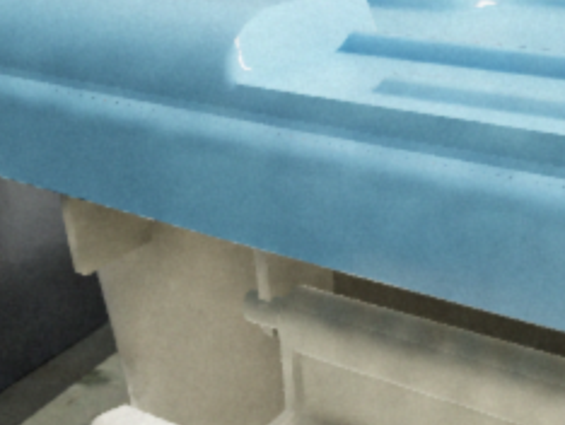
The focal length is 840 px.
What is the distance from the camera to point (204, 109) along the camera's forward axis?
0.076 metres

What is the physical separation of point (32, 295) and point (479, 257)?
0.341m

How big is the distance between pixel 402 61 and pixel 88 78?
3.1cm

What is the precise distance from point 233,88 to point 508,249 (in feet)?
0.094

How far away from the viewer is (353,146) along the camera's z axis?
0.067 m

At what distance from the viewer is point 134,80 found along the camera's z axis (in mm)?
81

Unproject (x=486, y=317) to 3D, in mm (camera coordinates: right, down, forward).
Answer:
(21, 11, 83)

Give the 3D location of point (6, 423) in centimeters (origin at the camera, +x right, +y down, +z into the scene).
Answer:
(-10.5, 8.1, 33.9)

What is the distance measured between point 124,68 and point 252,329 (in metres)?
0.040

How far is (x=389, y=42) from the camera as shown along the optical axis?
7.9 centimetres

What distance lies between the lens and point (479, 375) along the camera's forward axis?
70 mm

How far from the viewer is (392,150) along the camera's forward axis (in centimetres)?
6.5

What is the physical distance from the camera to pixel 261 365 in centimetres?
10.9

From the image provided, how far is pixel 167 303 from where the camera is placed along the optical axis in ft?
0.378

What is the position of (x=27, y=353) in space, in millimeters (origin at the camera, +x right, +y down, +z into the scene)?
(-108, 61, 379)

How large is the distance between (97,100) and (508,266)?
44 mm

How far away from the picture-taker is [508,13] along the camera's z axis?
0.108 m

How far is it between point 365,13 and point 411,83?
2.6cm
